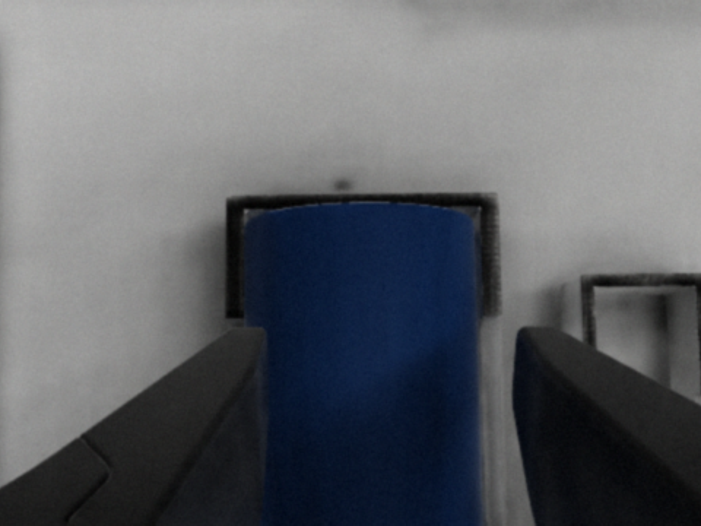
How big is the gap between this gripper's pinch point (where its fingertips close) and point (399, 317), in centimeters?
1.2

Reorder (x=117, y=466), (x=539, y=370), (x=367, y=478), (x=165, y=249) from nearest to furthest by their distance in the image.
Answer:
(x=117, y=466) < (x=539, y=370) < (x=367, y=478) < (x=165, y=249)

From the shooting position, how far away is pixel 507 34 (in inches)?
6.39

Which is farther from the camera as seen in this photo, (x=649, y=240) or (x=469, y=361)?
(x=649, y=240)

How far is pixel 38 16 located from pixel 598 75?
96 millimetres

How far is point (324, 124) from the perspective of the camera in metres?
0.160

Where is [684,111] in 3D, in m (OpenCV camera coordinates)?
(0.056, -0.025, 0.161)

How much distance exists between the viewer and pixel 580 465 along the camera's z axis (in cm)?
8.7

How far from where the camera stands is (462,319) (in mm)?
129

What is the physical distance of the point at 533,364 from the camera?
101mm

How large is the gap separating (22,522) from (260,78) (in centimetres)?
11.0

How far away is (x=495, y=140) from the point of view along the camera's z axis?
0.525 feet

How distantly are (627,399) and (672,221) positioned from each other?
0.265 ft

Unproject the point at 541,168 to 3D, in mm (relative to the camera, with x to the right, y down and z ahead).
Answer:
(32, -16, 160)

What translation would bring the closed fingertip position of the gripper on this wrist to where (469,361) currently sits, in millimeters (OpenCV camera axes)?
(11, 1, 18)

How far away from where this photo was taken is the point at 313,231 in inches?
4.91

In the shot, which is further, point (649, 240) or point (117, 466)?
point (649, 240)

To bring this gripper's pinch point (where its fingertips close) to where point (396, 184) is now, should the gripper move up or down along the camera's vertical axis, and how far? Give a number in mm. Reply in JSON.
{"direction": "up", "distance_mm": 26}

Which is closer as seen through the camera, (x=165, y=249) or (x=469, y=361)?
(x=469, y=361)

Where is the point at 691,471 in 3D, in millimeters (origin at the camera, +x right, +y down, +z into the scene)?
(25, 15, 71)

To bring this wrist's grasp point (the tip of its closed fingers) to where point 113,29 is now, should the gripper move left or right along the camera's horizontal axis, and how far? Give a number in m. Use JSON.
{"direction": "left", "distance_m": 0.045}

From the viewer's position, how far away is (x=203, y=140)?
0.159 meters

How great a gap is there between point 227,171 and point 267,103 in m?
0.014

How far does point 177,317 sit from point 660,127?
86 mm

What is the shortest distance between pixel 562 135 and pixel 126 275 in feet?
0.250

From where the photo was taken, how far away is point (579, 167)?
0.160 meters

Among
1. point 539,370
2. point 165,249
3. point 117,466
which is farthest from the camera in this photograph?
point 165,249
